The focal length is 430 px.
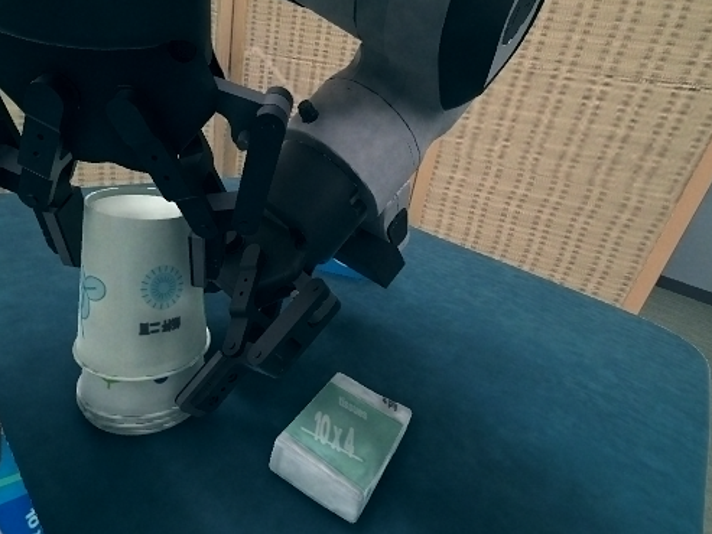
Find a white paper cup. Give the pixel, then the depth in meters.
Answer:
(126,228), 0.186 meters

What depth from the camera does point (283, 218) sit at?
249 mm

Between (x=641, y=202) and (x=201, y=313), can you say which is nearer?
(x=201, y=313)

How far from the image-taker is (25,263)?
360 millimetres

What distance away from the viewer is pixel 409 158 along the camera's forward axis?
27.8 cm

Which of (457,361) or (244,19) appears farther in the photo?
(244,19)

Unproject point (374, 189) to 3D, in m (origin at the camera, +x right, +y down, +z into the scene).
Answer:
(0.011, -0.048, 0.266)

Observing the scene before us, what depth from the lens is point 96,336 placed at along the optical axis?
0.668 feet

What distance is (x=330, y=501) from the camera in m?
0.208

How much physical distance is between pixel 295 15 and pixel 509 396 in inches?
35.04

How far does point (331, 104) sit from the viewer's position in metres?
0.261

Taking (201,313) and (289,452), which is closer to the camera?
(289,452)

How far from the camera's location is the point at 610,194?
0.817m

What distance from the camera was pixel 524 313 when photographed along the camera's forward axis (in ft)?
1.550

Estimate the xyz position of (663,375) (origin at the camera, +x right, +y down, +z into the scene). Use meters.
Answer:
(0.279, 0.100, 0.410)

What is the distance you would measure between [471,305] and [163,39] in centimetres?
40.1

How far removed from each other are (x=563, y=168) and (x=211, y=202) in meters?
0.794

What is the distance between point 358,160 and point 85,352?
0.183 meters
